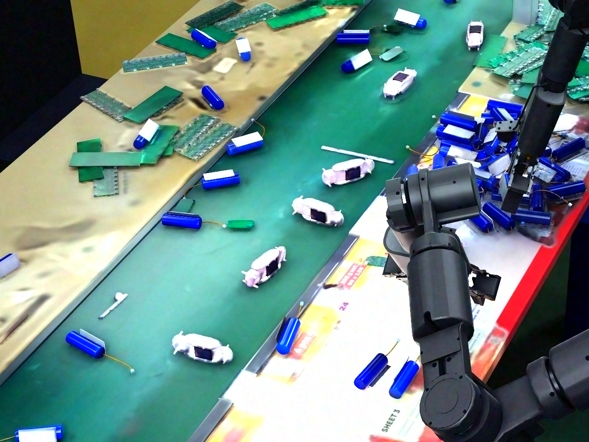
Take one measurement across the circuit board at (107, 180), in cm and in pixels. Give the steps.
Real size ≈ 4.3 cm
Endpoints: (93, 181), (118, 180)
Apparent size = √((118 - 93)² + (181 - 180)²) = 25 px
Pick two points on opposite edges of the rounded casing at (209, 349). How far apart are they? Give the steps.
Real size ≈ 9.6 cm
Endpoints: (172, 340), (233, 356)
Apparent size = √((233 - 172)² + (356 - 340)²) = 63 px
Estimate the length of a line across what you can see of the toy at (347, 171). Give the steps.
Real size ≈ 9.7 cm
Endpoints: (322, 178), (374, 164)
Apparent size = √((374 - 322)² + (178 - 164)²) = 54 px
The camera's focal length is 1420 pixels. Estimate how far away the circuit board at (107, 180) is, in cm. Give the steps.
Distance = focal length · real size / apparent size = 1420 · 4.3 / 25 = 244.2 cm
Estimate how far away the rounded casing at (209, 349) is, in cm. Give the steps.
Distance = focal length · real size / apparent size = 1420 · 9.6 / 63 = 216.4 cm
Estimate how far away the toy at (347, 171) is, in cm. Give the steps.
Distance = focal length · real size / apparent size = 1420 · 9.7 / 54 = 255.1 cm
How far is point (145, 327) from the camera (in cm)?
214.7
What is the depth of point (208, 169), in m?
2.477
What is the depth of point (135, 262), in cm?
227.9
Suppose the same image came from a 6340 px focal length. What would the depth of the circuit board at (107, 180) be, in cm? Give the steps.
Distance = focal length · real size / apparent size = 6340 · 4.3 / 25 = 1090.5 cm
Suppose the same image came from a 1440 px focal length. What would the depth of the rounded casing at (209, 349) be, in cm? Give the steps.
Distance = focal length · real size / apparent size = 1440 · 9.6 / 63 = 219.4 cm
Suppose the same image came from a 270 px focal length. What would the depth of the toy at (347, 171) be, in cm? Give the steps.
Distance = focal length · real size / apparent size = 270 · 9.7 / 54 = 48.5 cm
